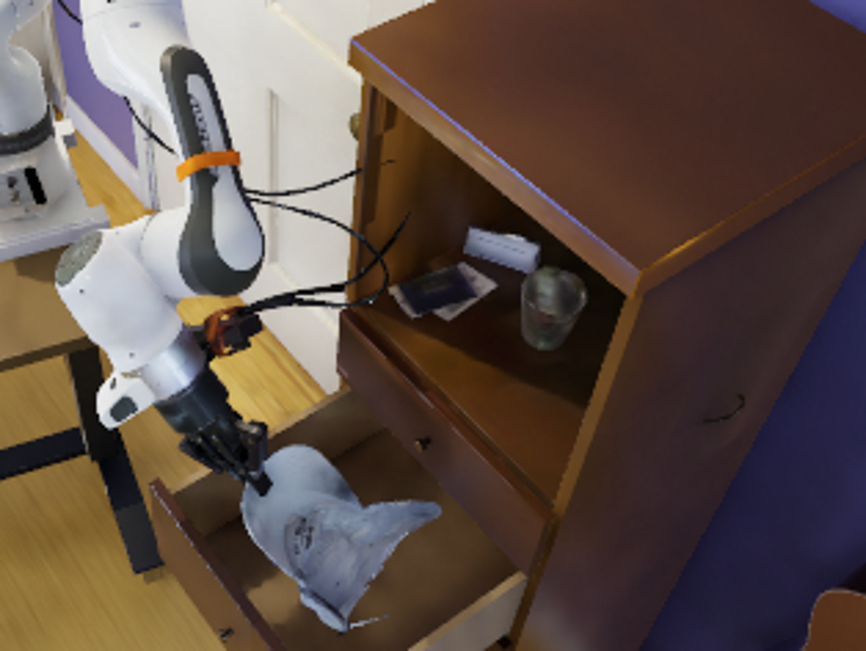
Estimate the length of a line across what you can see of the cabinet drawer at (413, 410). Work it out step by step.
Real span ≈ 35.2 cm
Edges: (339, 330), (543, 549)
Span in the image = √((543 − 339)² + (549 − 330)²) = 299 px
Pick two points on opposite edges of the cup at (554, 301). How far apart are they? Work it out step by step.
Real span ≈ 9.1 cm
Edges: (554, 267), (554, 347)
Span in the image = 347 − 267 = 80 px
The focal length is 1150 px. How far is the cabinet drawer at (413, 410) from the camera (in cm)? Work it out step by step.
Distance = focal length × real span / span in the image = 1150 × 35.2 / 299 = 135.4 cm
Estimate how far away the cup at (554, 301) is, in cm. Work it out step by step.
Distance = focal length × real span / span in the image = 1150 × 9.1 / 80 = 130.8 cm
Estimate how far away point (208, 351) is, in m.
1.26
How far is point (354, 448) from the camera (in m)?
1.59
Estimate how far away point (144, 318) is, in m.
1.18
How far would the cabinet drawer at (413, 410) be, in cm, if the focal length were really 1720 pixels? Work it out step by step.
Distance = focal length × real span / span in the image = 1720 × 35.2 / 299 = 202.5 cm
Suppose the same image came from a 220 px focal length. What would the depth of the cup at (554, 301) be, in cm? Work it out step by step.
Distance = focal length × real span / span in the image = 220 × 9.1 / 80 = 25.0 cm
